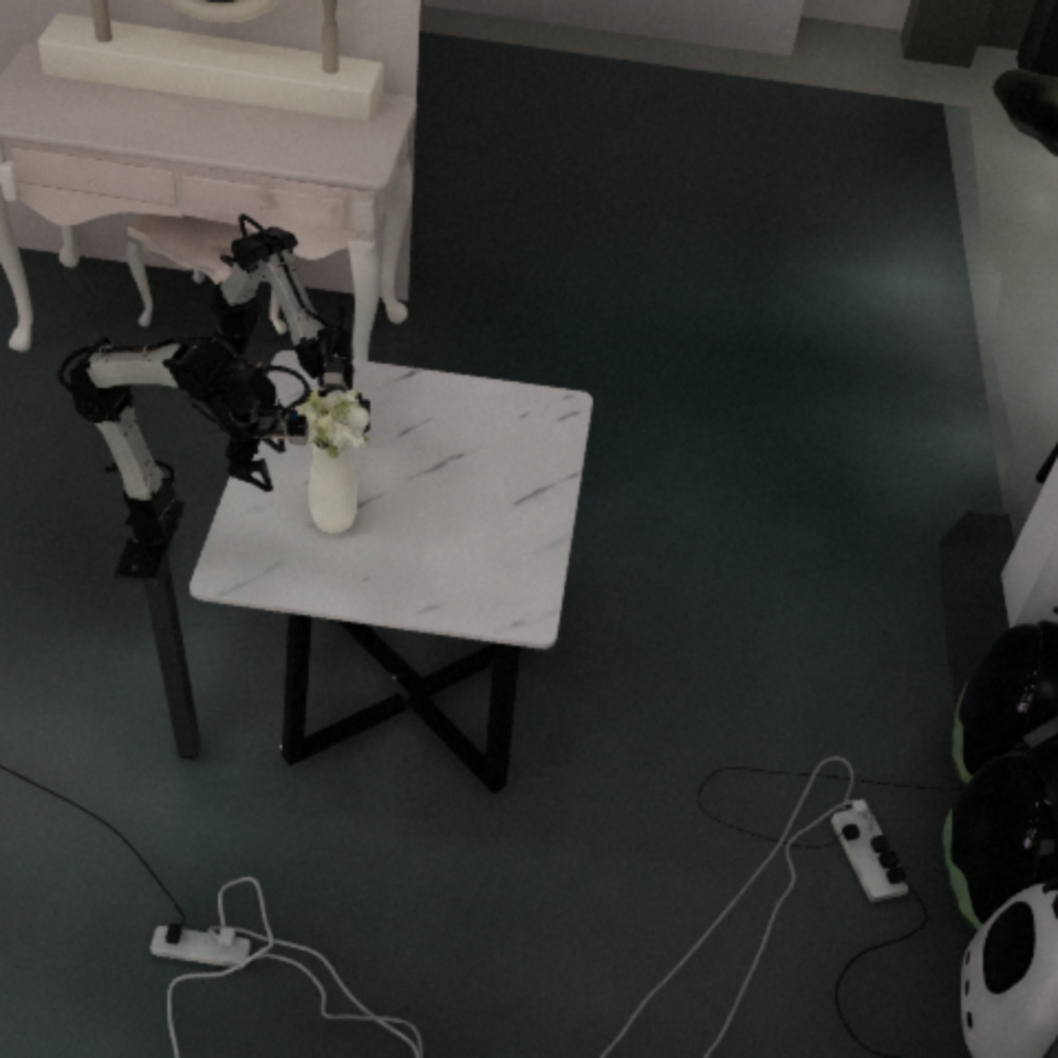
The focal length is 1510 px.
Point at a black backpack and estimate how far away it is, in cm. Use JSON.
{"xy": [1034, 807], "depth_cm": 313.8}
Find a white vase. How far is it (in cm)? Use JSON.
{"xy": [329, 514], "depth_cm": 294.7}
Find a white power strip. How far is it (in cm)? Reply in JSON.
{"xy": [851, 823], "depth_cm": 351.1}
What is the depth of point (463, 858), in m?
3.381
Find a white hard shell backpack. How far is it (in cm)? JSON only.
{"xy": [1037, 964], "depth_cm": 296.4}
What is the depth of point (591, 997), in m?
3.186
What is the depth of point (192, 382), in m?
2.505
